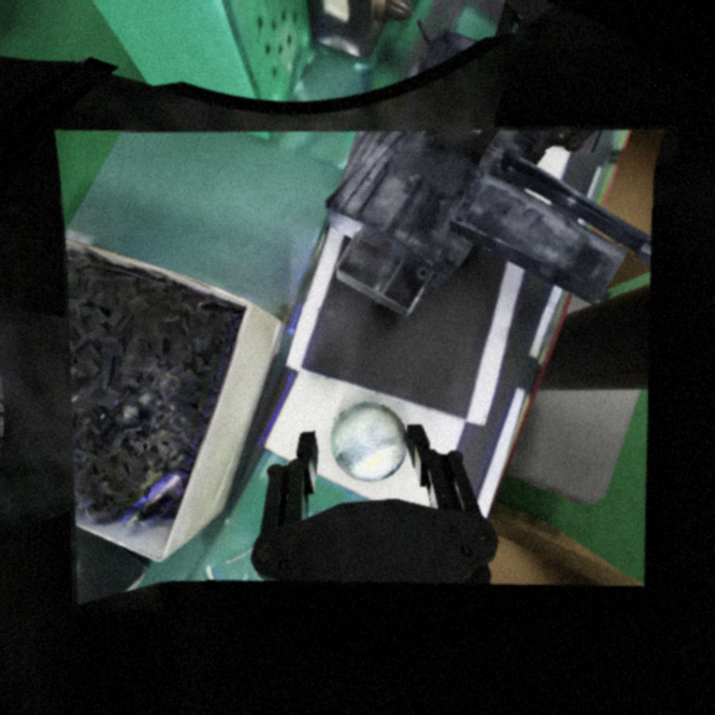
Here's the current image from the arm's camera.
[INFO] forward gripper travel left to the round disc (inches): 0.3
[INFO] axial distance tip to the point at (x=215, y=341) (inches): 1.0
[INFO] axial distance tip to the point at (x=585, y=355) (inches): 8.6
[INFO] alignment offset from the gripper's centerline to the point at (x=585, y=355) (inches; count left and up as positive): -12.6, -2.1
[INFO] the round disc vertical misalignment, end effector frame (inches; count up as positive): -0.9
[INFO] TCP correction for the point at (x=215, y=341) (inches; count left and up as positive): 3.4, 2.0
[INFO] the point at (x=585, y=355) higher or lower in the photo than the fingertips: higher
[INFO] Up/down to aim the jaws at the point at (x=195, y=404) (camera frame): up
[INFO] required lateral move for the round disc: right
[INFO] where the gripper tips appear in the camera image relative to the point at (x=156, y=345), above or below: below
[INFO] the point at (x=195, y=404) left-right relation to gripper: left
